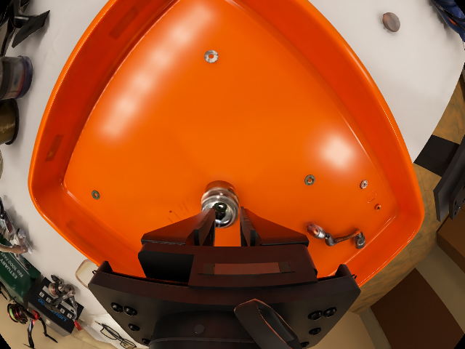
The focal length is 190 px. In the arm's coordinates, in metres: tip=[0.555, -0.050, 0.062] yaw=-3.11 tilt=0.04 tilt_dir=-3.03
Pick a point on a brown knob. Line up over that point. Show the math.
Brown knob: at (393, 25)
Where the gripper would land: (227, 205)
Offset right in the picture: about 0.177 m
Offset up in the picture: about 0.192 m
Picture right, in the arm's axes = (cos(yaw), sin(yaw)) = (cos(-3.11), sin(-3.11)) = (-1.000, -0.032)
Picture up, in the arm's axes = (-sin(yaw), cos(yaw)) = (0.032, -1.000)
Move = offset right * picture right + offset up * picture up = 0.177 * (-1.000, -0.032) + 0.192 * (0.032, -1.000) = (-0.171, -0.198) m
Target = tip + move = (0.555, -0.050) + (-0.171, -0.198) = (0.384, -0.248) m
Length of the move = sqrt((-0.171)^2 + (-0.198)^2) = 0.262 m
Lined up before the move (within 0.02 m)? 0.262 >= 0.02, so no
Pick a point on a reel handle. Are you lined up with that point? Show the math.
Reel handle: at (317, 230)
Where the gripper would land: (227, 205)
Offset right in the picture: about 0.095 m
Offset up in the picture: about -0.038 m
Picture right, in the arm's axes = (cos(yaw), sin(yaw)) = (cos(-3.11), sin(-3.11)) = (-1.000, -0.032)
Picture up, in the arm's axes = (-sin(yaw), cos(yaw)) = (0.032, -1.000)
Move = offset right * picture right + offset up * picture up = 0.095 * (-1.000, -0.032) + (-0.038) * (0.032, -1.000) = (-0.096, 0.035) m
Target = tip + move = (0.555, -0.050) + (-0.096, 0.035) = (0.459, -0.015) m
Length of the move = sqrt((-0.096)^2 + 0.035^2) = 0.102 m
Lined up (within 0.02 m)? 0.102 >= 0.02, so no
